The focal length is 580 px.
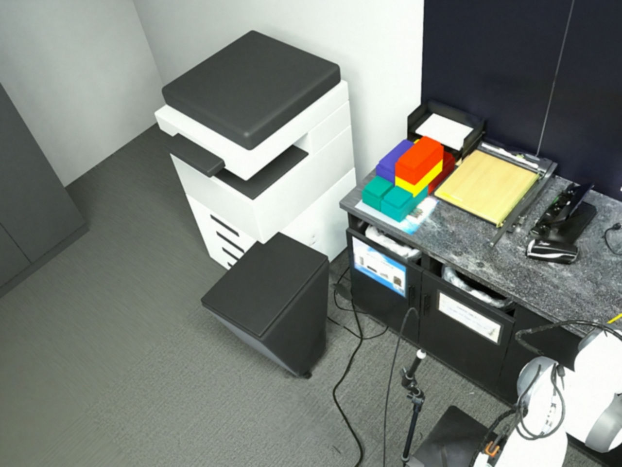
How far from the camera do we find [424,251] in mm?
2219

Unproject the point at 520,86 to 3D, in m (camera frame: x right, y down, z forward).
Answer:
(0.798, -0.559, 2.214)

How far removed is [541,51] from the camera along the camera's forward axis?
2063 millimetres

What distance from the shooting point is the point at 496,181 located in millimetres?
2310

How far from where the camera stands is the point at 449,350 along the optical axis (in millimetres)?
2615

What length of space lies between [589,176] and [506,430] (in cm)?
108.3

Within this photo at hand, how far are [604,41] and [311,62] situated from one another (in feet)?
3.799

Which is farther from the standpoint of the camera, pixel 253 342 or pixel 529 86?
pixel 253 342

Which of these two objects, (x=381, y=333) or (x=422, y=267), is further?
(x=381, y=333)

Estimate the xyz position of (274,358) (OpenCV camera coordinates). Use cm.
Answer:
(-17.2, 58.4, 271.7)

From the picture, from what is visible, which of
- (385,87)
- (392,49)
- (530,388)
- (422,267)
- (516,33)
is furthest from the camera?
(385,87)

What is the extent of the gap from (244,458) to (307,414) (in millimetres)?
343

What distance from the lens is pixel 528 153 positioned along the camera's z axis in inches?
92.60

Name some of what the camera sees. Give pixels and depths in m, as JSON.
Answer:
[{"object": "black hole punch", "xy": [569, 228], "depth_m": 2.163}, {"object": "cabinet door", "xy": [445, 334], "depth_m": 2.546}, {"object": "red toy brick", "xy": [445, 171], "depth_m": 2.402}, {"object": "teal toy brick", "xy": [401, 206], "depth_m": 2.252}, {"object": "paper cutter", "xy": [488, 197], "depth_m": 2.260}]

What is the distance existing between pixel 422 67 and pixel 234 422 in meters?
1.826

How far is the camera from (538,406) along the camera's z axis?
1166mm

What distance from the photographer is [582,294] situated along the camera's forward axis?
199.1cm

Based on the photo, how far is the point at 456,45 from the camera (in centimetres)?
229.1
